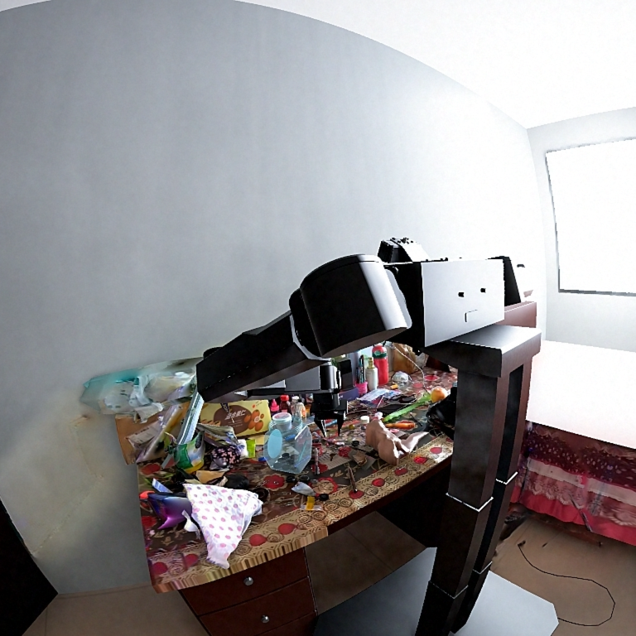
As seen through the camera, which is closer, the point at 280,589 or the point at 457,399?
the point at 457,399

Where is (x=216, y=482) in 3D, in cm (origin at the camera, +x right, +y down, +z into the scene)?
(-26.5, 43.0, 73.6)

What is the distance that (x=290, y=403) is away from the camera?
3.754ft

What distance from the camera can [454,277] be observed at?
0.45 metres

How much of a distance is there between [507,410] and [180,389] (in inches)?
35.69

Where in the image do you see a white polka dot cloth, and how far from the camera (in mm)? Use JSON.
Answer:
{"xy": [220, 527], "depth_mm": 541}

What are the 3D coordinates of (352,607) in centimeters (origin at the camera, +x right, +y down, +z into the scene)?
(11.1, 93.3, 73.4)

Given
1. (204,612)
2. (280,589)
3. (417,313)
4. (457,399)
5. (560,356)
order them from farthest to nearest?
1. (560,356)
2. (280,589)
3. (204,612)
4. (457,399)
5. (417,313)

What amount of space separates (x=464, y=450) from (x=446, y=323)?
0.684ft

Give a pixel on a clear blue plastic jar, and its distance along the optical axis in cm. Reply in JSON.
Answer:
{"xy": [291, 431], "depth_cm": 80.7}

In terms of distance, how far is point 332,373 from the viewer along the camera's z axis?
78.1 centimetres

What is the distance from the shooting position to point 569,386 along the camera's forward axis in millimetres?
1368

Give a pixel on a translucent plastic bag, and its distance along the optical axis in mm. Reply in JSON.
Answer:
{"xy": [133, 383], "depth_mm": 900}

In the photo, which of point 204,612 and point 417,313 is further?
point 204,612

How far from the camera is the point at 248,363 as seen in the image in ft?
1.68

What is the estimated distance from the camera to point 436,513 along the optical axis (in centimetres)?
112.4

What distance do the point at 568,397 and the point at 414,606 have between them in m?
1.22

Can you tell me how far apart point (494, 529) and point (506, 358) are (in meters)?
0.41

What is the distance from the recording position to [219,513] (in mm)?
586

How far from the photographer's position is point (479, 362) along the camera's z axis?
1.314 ft

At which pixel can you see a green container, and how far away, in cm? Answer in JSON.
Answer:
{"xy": [194, 463], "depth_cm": 83.0}
